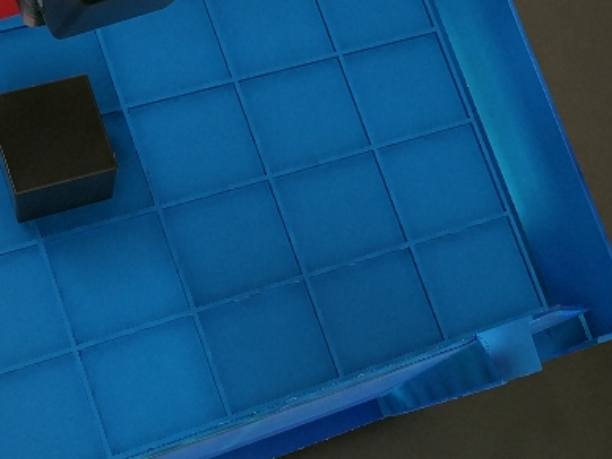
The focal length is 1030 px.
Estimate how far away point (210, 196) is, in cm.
38.6
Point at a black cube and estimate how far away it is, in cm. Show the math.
Position in the image: (60, 158)
Edge pixels: (36, 85), (69, 209)
Size in pixels = sqrt((69 - 36)^2 + (209 - 85)^2) = 128 px
Physical size ≈ 4.6 cm
Distance from the camera = focal length * physical size / size in pixels = 1030 * 4.6 / 128 = 37.0 cm
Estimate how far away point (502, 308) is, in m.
0.404
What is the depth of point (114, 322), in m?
0.368
